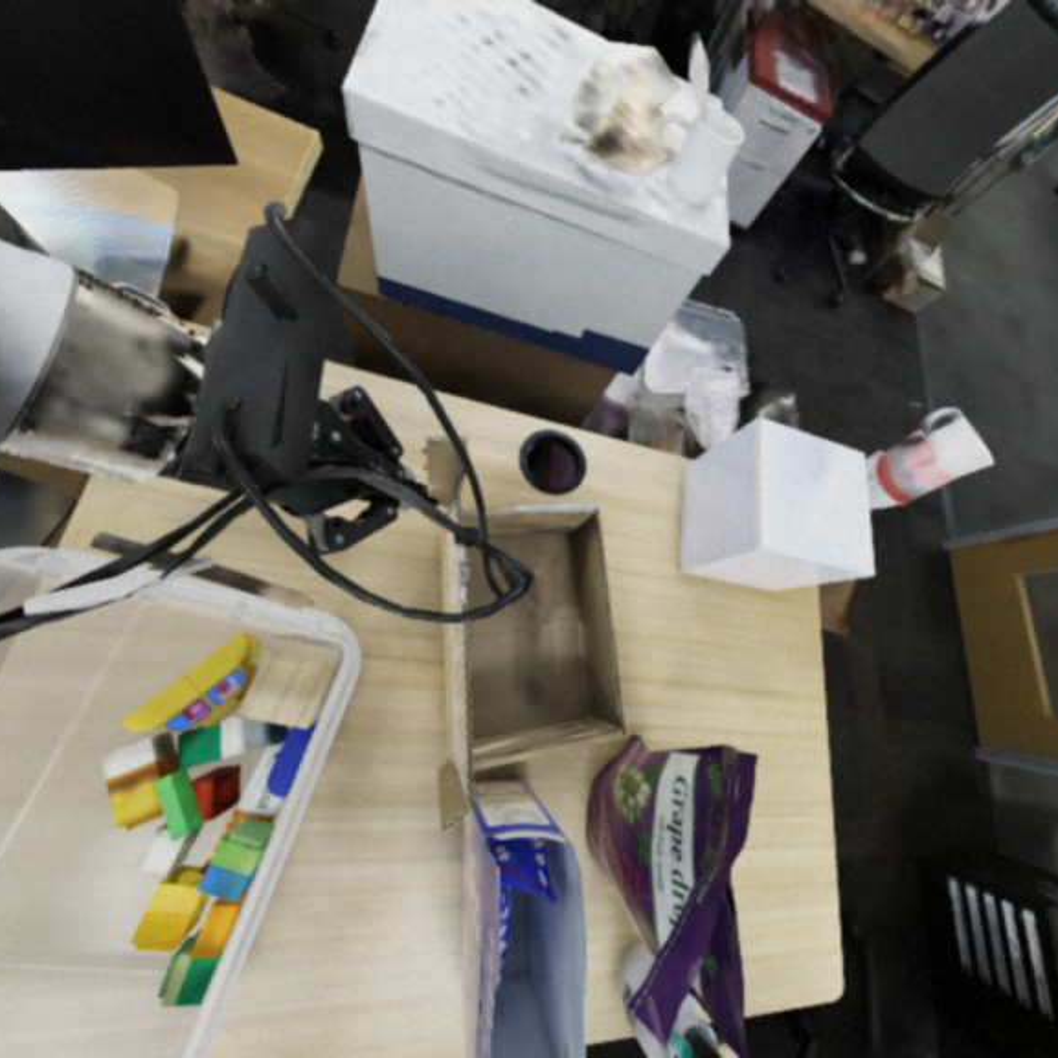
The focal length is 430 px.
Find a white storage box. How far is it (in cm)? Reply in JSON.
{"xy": [564, 289], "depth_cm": 69.2}
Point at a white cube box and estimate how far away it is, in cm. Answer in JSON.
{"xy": [772, 482], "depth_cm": 47.8}
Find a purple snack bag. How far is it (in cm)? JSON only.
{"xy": [669, 889], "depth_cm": 35.8}
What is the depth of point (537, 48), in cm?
59.0
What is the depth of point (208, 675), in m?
0.349
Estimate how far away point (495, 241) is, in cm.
62.2
